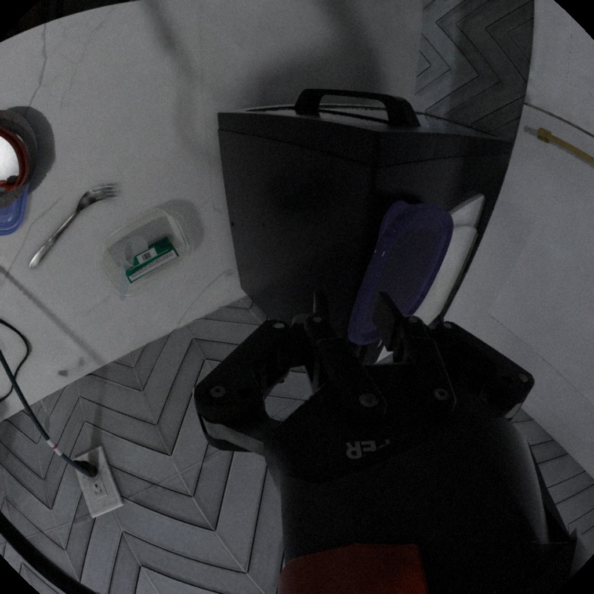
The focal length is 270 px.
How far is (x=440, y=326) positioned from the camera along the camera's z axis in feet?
0.397

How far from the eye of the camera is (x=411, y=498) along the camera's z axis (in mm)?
34

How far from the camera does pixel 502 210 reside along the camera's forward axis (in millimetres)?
331

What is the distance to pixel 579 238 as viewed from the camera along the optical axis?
0.767 feet

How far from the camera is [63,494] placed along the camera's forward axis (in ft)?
0.863

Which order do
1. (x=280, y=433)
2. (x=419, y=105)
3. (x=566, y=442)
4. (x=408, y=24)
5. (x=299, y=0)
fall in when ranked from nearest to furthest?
(x=280, y=433)
(x=299, y=0)
(x=566, y=442)
(x=408, y=24)
(x=419, y=105)

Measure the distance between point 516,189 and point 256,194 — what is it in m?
0.396

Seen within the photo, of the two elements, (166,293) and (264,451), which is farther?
(166,293)

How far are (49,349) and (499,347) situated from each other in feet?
2.914

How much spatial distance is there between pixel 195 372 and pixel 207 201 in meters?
0.328

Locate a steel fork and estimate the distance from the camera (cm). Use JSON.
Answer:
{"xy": [89, 199], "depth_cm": 30.7}

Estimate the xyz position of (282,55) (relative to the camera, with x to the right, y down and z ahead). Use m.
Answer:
(-0.026, -0.432, 0.348)

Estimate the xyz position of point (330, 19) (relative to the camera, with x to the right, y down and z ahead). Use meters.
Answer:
(0.066, -0.552, 0.332)

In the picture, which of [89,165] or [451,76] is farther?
[451,76]

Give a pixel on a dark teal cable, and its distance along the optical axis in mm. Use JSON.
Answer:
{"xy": [88, 471], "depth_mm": 290}

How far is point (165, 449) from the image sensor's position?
37.4 cm

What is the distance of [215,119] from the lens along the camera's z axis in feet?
1.202

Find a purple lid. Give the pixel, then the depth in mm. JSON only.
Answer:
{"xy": [407, 232], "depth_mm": 241}

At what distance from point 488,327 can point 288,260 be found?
40.6 cm

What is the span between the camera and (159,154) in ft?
1.133
